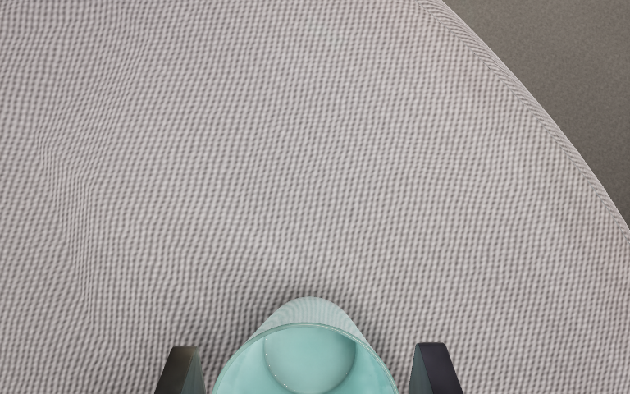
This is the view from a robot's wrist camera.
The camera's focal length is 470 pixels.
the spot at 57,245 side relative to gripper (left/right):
left
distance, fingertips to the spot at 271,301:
48 millimeters
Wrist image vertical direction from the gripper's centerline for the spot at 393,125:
up
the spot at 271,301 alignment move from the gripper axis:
left 15 millimeters, down 15 millimeters
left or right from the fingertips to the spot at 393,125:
right
